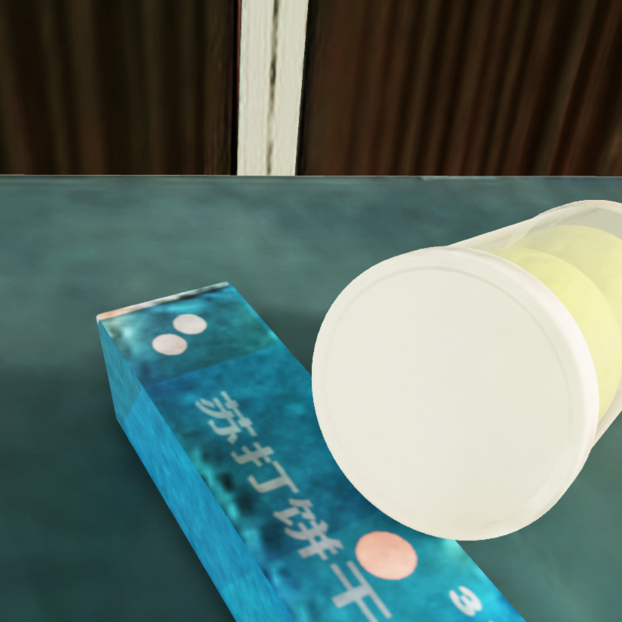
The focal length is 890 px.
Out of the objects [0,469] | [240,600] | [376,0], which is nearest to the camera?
[240,600]

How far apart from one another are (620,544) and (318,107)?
0.503 meters

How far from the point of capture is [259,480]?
0.794 feet

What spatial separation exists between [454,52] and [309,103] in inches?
4.97

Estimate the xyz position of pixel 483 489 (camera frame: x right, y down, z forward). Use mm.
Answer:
(42, 43, 215)

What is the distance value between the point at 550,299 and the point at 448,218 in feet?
0.824

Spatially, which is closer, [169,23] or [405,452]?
[405,452]

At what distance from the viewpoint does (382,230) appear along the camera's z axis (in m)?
0.437

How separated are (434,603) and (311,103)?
55.6 centimetres

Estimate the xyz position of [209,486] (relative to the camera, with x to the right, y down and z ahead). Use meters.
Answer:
(-0.027, 0.047, 0.239)

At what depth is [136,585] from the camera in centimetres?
26.6

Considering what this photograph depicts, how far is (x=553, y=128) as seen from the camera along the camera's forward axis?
2.614ft

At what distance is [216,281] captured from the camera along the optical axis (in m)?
0.393

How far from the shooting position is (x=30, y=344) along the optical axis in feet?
1.153

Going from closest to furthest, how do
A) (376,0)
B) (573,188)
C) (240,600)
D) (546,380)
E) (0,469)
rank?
(546,380), (240,600), (0,469), (573,188), (376,0)

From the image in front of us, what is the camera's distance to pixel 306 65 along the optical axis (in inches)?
27.37

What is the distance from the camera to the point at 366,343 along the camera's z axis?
0.225 meters

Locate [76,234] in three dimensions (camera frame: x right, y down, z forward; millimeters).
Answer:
(-109, -35, 416)

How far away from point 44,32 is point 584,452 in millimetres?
490

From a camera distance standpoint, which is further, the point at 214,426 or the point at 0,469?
the point at 0,469

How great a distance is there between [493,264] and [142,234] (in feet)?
0.813

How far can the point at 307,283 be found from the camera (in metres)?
0.396
